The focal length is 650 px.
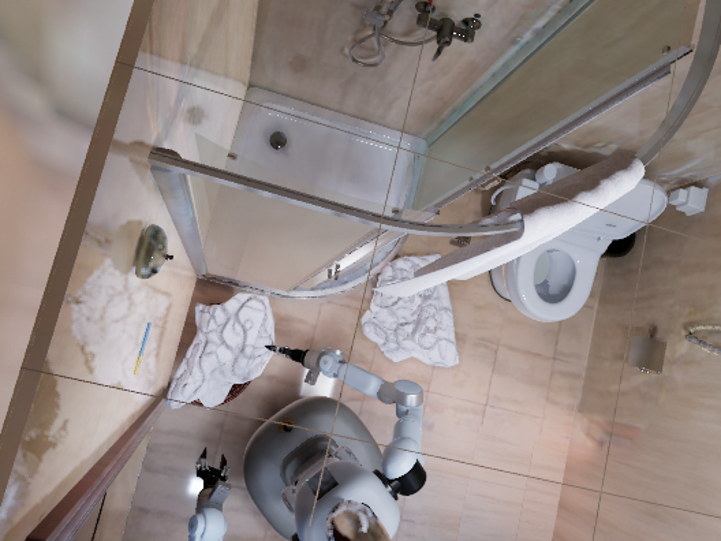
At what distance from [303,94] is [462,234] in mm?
2077

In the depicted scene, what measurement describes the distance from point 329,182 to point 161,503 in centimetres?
161.5

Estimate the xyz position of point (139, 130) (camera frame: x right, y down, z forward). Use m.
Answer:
(-0.281, -0.179, 0.832)

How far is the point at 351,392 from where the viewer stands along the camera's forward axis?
3067mm

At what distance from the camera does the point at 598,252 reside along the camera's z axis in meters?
2.852

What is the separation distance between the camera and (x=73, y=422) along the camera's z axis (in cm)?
90.7

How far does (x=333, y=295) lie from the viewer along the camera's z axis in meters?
3.092

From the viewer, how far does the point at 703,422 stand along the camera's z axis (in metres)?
2.441

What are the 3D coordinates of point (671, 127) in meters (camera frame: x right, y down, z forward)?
(0.541, -0.248, 1.132)

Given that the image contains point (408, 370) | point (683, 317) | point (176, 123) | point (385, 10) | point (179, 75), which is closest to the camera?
point (179, 75)

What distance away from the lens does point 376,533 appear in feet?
4.904

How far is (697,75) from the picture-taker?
117.0cm

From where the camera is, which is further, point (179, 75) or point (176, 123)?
point (176, 123)

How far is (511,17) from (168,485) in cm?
232.3

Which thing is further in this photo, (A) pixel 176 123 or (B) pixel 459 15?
(B) pixel 459 15

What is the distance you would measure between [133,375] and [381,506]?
74.8cm

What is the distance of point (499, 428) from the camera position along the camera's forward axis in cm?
320.4
